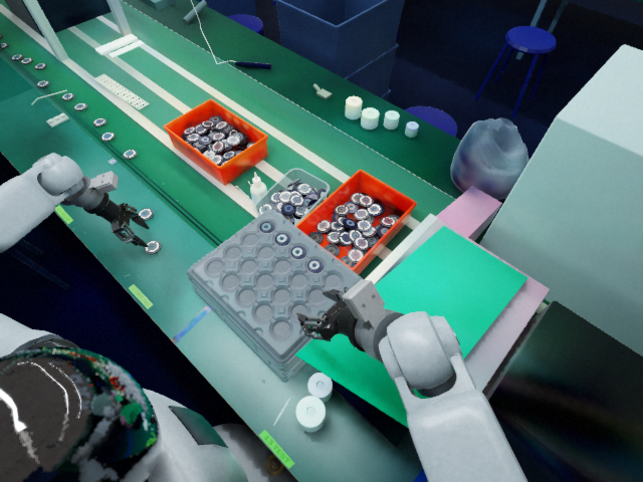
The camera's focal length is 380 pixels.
Operator: Tell me the distance between the point at (54, 330) and the red crate near (384, 191). Measure in feet.
Robot: 6
Operator: which one closer to camera, the point at (609, 314) or the point at (54, 330)?
Robot: point at (609, 314)
Operator: the depth at the red crate near (384, 191) in feet?
Robot: 4
Operator: distance camera the point at (503, 172)
Measure in feet.
Robot: 4
Operator: Which of the point at (583, 398) and the point at (232, 173) is at the greater distance from the camera?
Robot: point at (232, 173)
Operator: Quick one: depth of the point at (573, 210) in feet?
Robot: 3
Operator: Range to the point at (448, 178) in feet?
Robot: 4
